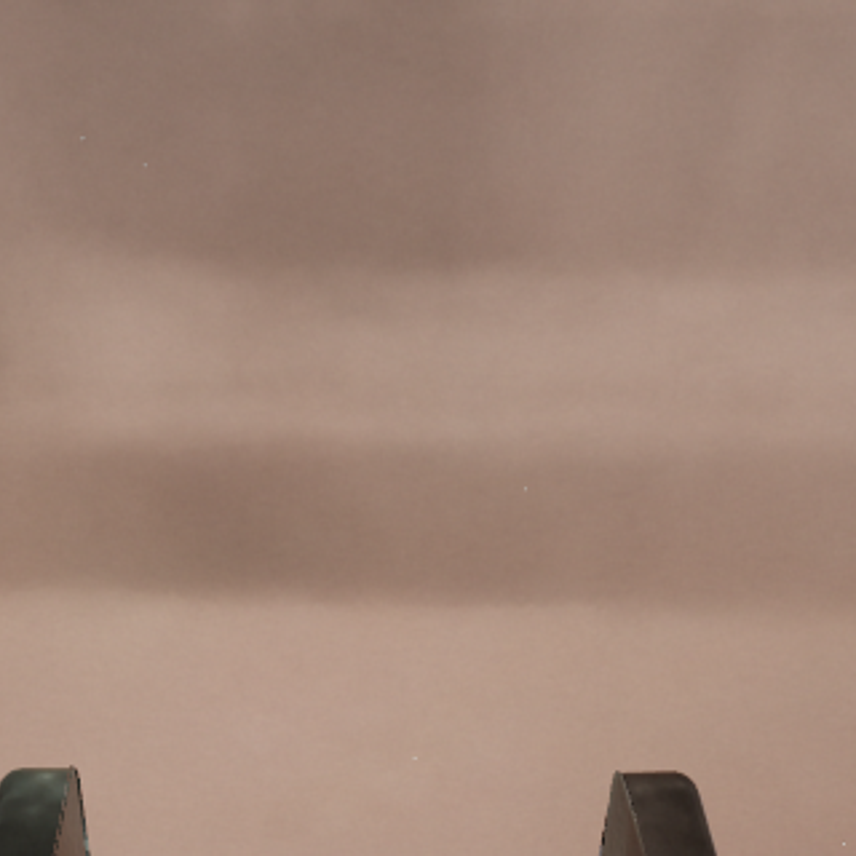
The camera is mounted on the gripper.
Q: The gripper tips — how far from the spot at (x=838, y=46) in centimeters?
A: 10.9 centimetres
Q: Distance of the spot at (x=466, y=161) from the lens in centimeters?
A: 18.1 centimetres
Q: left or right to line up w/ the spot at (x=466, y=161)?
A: Right
